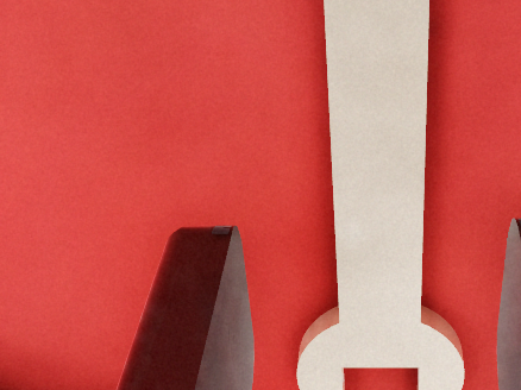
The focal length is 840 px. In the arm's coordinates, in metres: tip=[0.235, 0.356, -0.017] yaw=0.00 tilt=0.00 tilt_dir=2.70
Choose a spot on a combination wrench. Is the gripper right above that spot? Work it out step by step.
Combination wrench: pixel (390, 129)
Where the gripper would land: (375, 210)
Error right in the picture ≈ 0.001 m
Error up in the picture ≈ 0.011 m
Picture right, in the arm's axes = (cos(yaw), sin(yaw)) = (cos(0.00), sin(0.00)) = (1.000, 0.000)
Picture up, in the arm's axes = (-sin(yaw), cos(yaw)) = (0.000, 1.000)
Move = error right * picture right + error up * picture up = 0.001 * (1.000, 0.000) + 0.011 * (0.000, 1.000) = (0.001, 0.011) m
New position = tip + move = (0.235, 0.356) + (0.001, 0.011) = (0.236, 0.367) m
Distance to move = sqrt(0.001^2 + 0.011^2) = 0.011 m
Lined up (within 0.02 m)? 0.011 < 0.02, so yes
